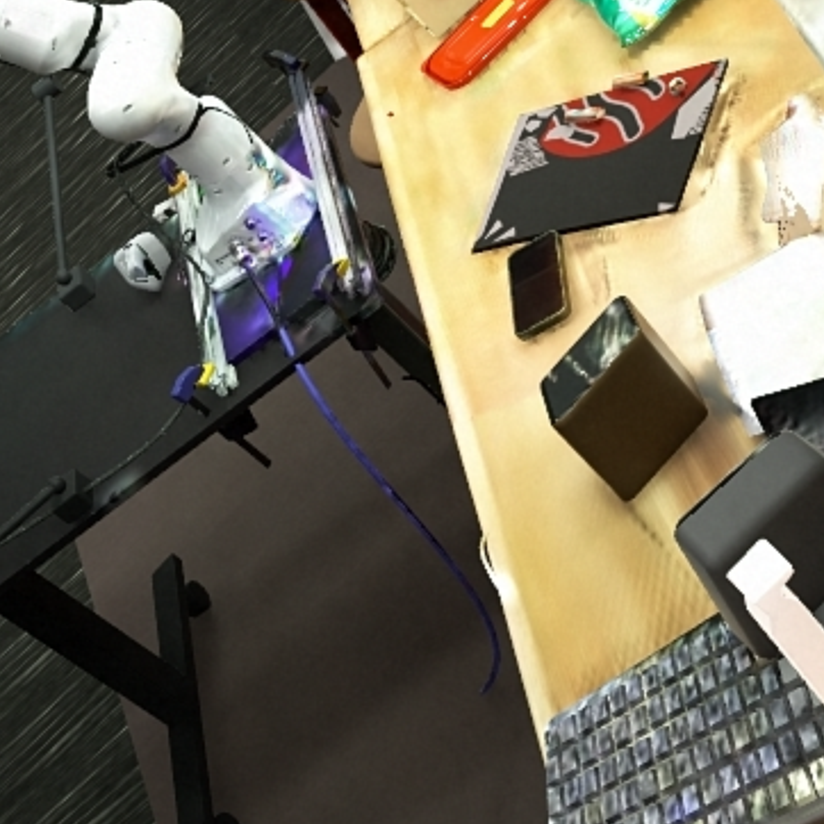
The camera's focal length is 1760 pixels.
Before the grasp: does the dark box near (597, 383) fit within a 0.9ft grip aperture? (Y/N) Y
